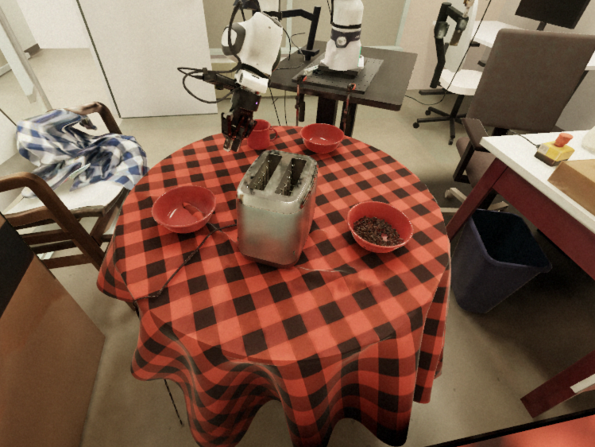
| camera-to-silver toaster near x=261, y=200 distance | 59 centimetres |
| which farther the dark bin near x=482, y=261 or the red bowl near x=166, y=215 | the dark bin |
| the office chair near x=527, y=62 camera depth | 146 centimetres |
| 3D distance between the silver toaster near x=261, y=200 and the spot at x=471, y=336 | 131 centimetres |
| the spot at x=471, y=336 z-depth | 143 centimetres |
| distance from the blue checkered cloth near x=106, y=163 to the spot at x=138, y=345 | 84 centimetres |
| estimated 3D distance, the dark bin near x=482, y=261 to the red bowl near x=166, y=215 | 122 centimetres |
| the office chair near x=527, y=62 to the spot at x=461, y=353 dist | 144 centimetres |
